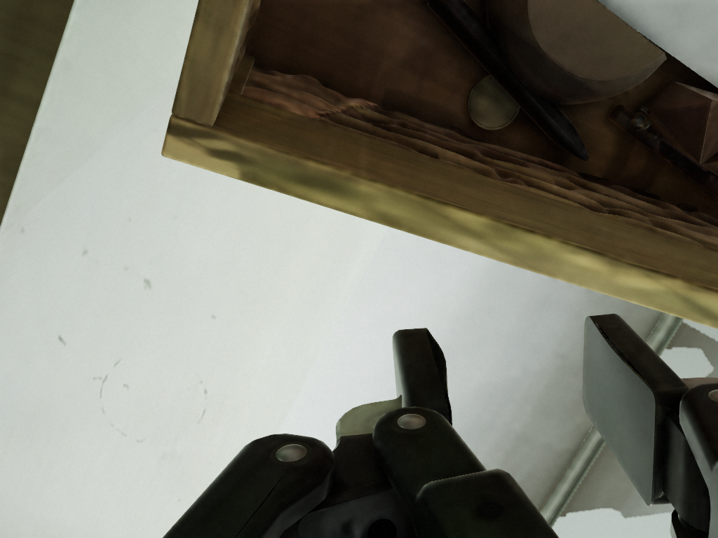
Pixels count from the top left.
1. Compute the depth of the point at (691,103) in camera coordinates. Report lengths in centimetres.
The depth is 28 centimeters.
2. Compute the depth of the long dark strip @ (455,21) in camera coordinates. Report lengths in centimetres.
The depth is 28 centimeters.
3. Compute the depth of the point at (380,190) in camera coordinates. Report lengths in centimetres.
The depth is 20 centimeters.
4. Compute the depth of the brownish rounded slab @ (558,47) in camera coordinates. Report lengths in centimetres.
The depth is 27 centimeters.
